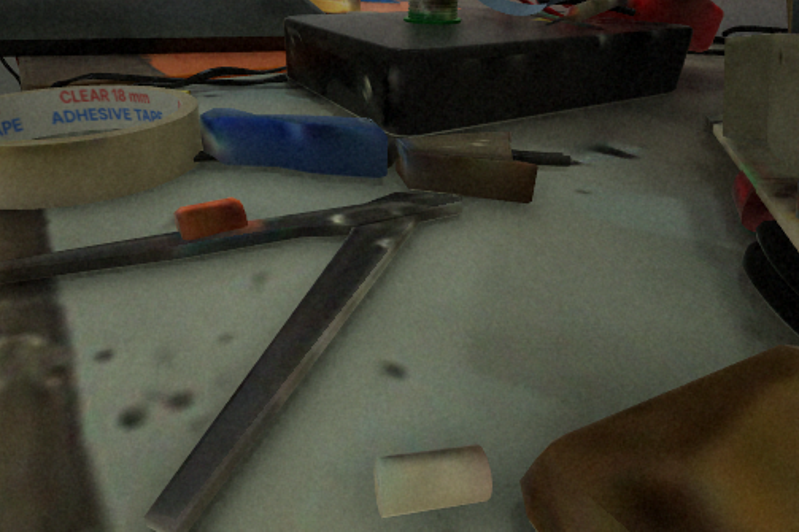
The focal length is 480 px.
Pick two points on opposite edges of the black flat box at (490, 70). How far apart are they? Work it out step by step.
Actual size ≈ 23.3 cm
Edges: (291, 78), (684, 64)
Size in pixels = √((684 − 291)² + (78 − 64)²) = 393 px
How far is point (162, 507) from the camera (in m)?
0.063
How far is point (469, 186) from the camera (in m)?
0.157
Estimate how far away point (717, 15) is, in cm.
34.7
